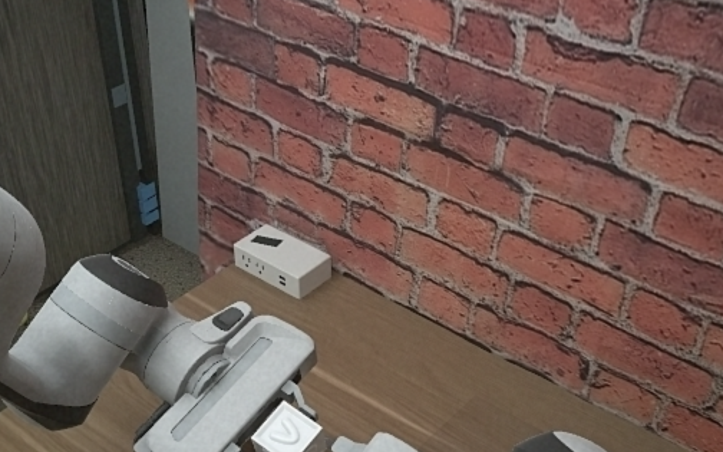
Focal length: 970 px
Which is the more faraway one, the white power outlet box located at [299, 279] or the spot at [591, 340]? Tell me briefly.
My answer is the white power outlet box located at [299, 279].
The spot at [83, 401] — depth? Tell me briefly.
It's about 0.93 meters away.
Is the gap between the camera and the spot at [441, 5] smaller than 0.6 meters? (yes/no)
no
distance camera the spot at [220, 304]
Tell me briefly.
The spot at [220, 304] sits about 1.46 meters away.
